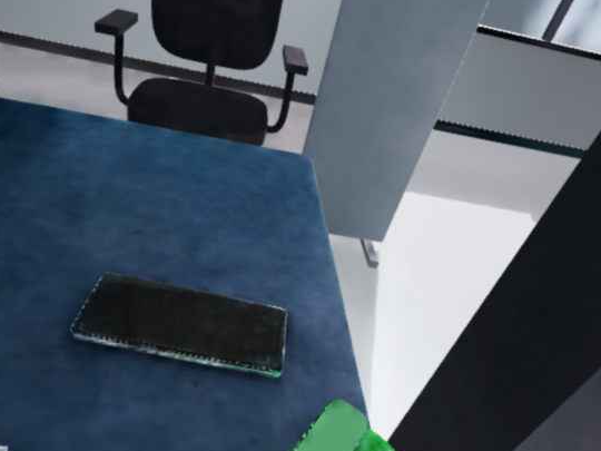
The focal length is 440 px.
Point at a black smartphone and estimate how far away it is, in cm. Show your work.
Position in the image: (138, 315)
Endpoints: (84, 303), (284, 343)
Apparent span = sqrt((284 - 84)**2 + (343 - 303)**2) = 204 px
Actual span ~ 16.0 cm
Distance = focal length * actual span / apparent span = 440 * 16.0 / 204 = 34.5 cm
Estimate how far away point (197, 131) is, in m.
1.395
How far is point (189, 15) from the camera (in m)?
1.579
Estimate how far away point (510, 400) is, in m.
0.393
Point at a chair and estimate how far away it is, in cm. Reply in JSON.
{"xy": [204, 18], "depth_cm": 158.6}
